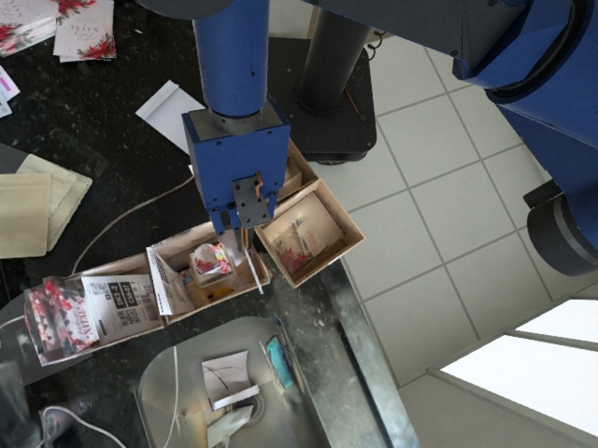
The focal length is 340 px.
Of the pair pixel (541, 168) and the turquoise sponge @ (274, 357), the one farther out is pixel (541, 168).
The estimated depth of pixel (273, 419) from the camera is 2.6 feet.
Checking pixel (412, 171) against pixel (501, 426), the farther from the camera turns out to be pixel (412, 171).
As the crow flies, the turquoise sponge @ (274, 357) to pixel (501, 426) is 2.7 feet.
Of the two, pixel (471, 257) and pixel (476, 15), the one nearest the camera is pixel (476, 15).
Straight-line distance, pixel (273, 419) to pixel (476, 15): 2.8 feet.
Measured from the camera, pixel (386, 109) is 5.9 feet away.
